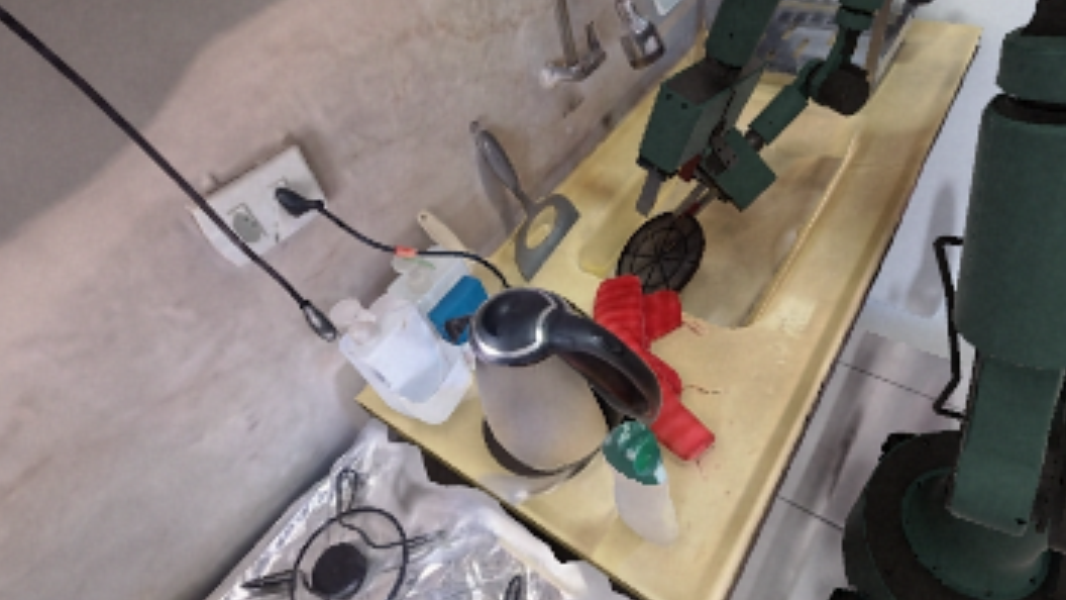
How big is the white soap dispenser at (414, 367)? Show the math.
Real span ≈ 18.9 cm
Opposite edges: (351, 300), (454, 410)
Span in pixels = √((454 − 351)² + (410 − 300)²) = 151 px
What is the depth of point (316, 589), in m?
0.65
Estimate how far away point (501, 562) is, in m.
0.65
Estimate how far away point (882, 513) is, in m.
1.15
